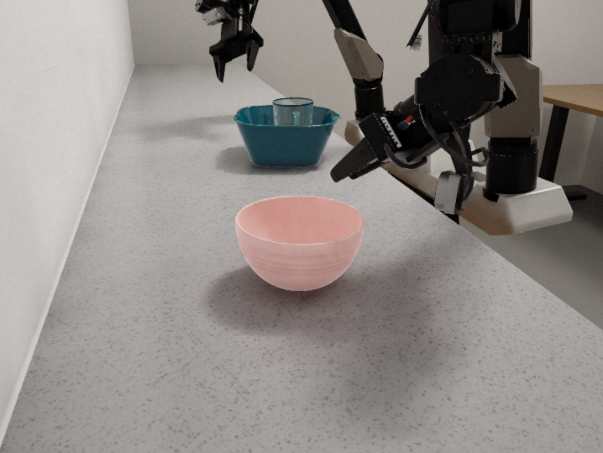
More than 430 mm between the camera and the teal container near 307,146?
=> yes
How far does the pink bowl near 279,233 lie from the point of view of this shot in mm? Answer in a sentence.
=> The pink bowl near 279,233 lies at roughly 648 mm from the camera.
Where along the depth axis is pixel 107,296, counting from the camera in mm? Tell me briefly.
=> The distance between the lens and pixel 107,296 is 569 mm.
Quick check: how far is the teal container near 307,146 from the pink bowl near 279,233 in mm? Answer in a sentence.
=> The Euclidean distance from the teal container near 307,146 to the pink bowl near 279,233 measures 389 mm.
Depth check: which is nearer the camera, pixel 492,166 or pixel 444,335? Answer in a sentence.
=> In the comparison between pixel 492,166 and pixel 444,335, the closer to the camera is pixel 444,335.
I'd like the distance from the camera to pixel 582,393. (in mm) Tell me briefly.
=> The photo places pixel 582,393 at a depth of 439 mm.
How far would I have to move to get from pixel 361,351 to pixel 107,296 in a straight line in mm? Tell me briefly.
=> The Euclidean distance from pixel 361,351 to pixel 107,296 measures 288 mm.
